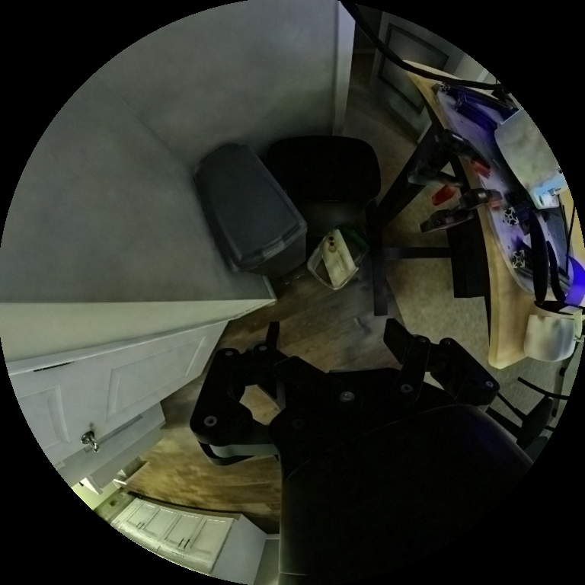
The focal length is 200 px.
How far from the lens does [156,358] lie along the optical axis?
60.0 cm

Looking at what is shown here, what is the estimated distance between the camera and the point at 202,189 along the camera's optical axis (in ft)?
1.800

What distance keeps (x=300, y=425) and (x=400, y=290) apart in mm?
1183

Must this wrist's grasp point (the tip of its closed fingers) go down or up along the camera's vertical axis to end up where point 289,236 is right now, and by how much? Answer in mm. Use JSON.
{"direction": "up", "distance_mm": 175}

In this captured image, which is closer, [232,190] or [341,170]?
[232,190]

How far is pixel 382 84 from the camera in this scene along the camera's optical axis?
2.934 ft

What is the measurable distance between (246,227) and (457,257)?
108.6 cm

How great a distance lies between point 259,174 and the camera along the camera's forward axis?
0.530m

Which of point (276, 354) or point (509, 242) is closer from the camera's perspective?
point (276, 354)

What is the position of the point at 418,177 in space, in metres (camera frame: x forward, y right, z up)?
(0.266, 0.218, 0.198)

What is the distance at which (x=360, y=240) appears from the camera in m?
0.836

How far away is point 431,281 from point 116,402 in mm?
1627

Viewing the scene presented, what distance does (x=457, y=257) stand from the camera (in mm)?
854

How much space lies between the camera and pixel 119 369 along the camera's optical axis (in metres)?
0.420

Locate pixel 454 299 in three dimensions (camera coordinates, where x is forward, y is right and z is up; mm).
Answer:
(1023, 1042, -47)

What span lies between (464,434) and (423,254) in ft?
3.840

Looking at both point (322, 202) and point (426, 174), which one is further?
point (322, 202)

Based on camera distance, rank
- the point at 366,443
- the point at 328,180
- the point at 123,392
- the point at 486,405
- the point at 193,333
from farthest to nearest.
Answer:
the point at 328,180 → the point at 193,333 → the point at 123,392 → the point at 486,405 → the point at 366,443

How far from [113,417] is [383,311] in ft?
4.212

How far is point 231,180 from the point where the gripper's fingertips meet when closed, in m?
0.564

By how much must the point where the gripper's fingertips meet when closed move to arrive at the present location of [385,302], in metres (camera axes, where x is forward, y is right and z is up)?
(0.801, 0.441, -0.024)

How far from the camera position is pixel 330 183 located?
961mm

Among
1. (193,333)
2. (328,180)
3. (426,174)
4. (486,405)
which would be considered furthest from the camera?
(328,180)

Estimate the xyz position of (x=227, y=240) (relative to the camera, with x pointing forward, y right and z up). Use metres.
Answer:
(0.533, -0.180, 0.145)

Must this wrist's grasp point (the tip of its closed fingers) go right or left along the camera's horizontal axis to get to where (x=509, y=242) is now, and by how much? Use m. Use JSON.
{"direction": "right", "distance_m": 0.291}

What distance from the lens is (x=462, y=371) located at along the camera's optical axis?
0.080m

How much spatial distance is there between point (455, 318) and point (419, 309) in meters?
0.305
